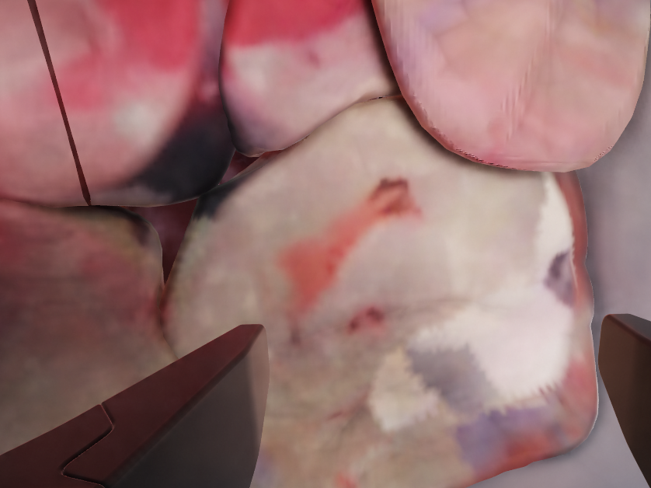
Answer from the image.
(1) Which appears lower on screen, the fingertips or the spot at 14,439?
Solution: The spot at 14,439.
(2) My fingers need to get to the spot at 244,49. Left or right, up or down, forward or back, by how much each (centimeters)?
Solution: Left 4.9 cm, up 4.6 cm and forward 10.8 cm.
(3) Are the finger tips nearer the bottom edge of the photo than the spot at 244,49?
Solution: Yes.
